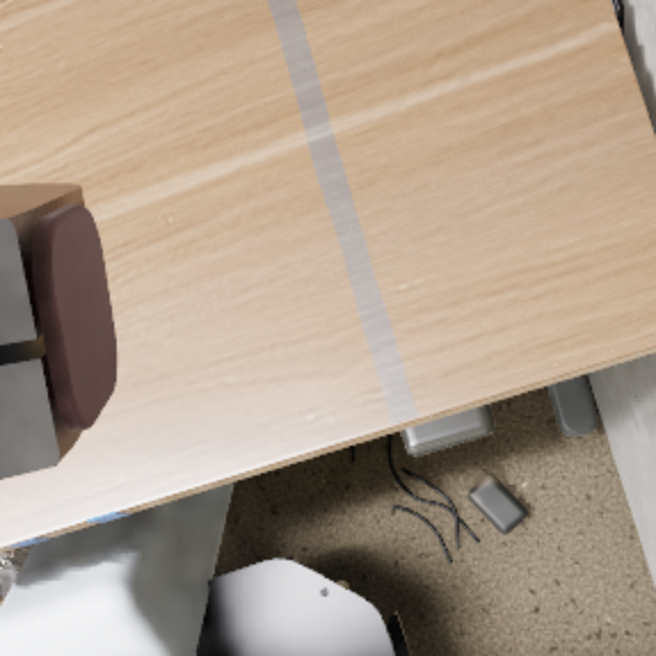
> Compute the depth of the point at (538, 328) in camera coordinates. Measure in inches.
approximately 23.2 in
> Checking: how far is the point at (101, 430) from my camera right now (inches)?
approximately 25.5 in
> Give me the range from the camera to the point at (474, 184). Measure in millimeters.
approximately 622 mm
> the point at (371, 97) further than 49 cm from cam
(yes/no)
yes
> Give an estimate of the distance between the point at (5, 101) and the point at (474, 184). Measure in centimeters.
approximately 37.0 cm
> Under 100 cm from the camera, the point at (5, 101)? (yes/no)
yes
